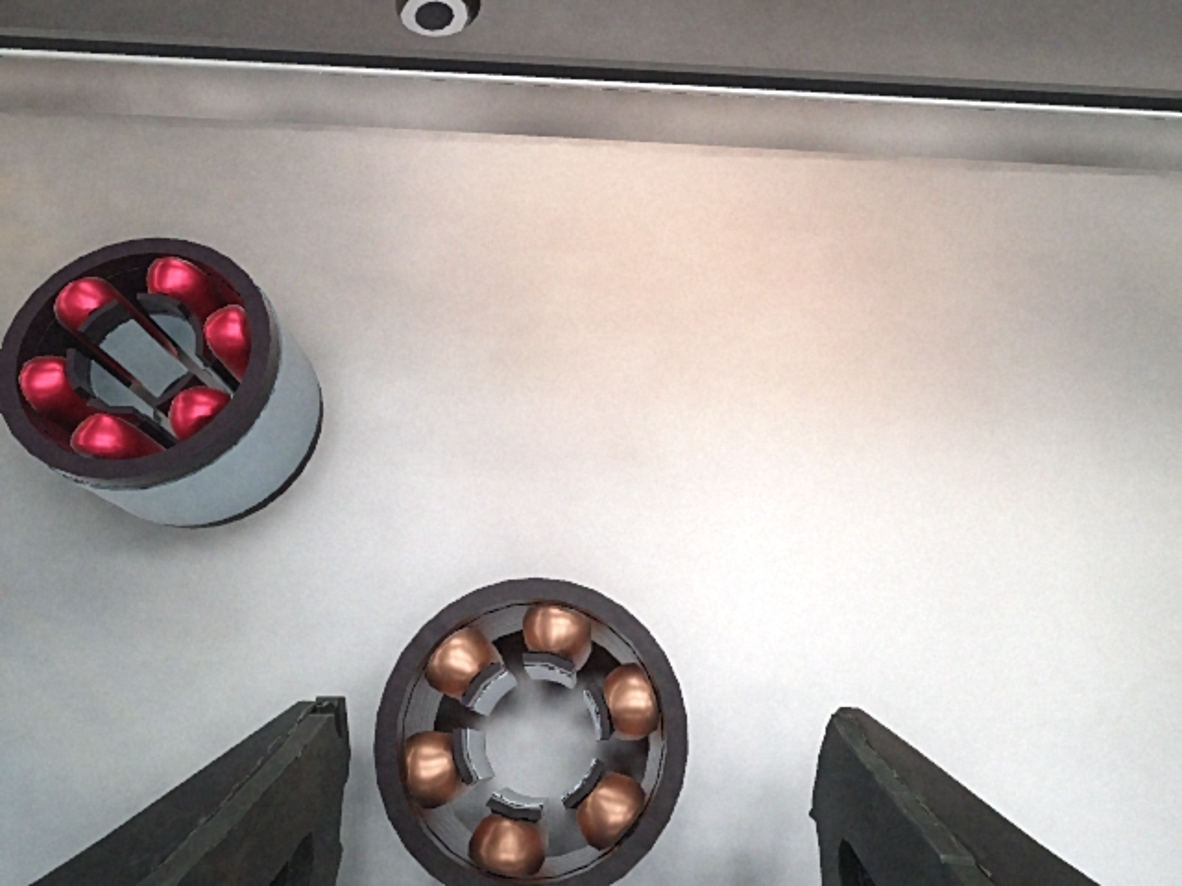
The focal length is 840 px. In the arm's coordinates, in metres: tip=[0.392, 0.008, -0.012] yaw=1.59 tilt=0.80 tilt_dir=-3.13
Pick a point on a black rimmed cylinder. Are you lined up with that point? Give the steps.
Black rimmed cylinder: pixel (458, 630)
Going straight down, the gripper lands at: (580, 749)
Offset right in the picture ≈ -0.015 m
Offset up in the picture ≈ 0.013 m
Picture right, in the arm's axes = (cos(yaw), sin(yaw)) = (cos(1.59), sin(1.59)) = (-0.019, 1.000)
Picture up, in the arm's axes = (-sin(yaw), cos(yaw)) = (-1.000, -0.019)
Move = offset right × picture right + offset up × picture up = -0.015 × (-0.019, 1.000) + 0.013 × (-1.000, -0.019) = (-0.013, -0.015) m
New position = tip + move = (0.392, 0.008) + (-0.013, -0.015) = (0.379, -0.007) m
Distance to move = √((-0.013)² + (-0.015)²) = 0.01985 m
Lined up (within 0.02 m)? 0.01985 < 0.02, so yes
